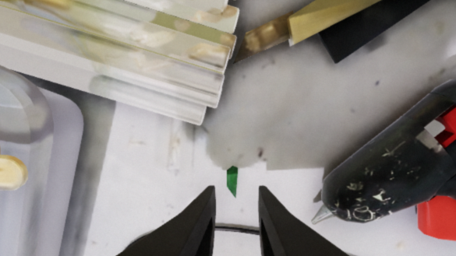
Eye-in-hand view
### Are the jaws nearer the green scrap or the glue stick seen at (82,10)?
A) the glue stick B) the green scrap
B)

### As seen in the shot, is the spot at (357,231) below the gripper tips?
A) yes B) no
A)

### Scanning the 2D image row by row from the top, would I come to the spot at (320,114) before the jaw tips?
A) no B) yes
B)

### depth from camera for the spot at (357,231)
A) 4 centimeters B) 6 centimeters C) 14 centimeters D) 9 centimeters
C)

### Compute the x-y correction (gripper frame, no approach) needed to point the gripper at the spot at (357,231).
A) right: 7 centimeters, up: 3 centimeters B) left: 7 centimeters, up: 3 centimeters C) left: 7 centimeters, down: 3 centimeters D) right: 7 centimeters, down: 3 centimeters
D)

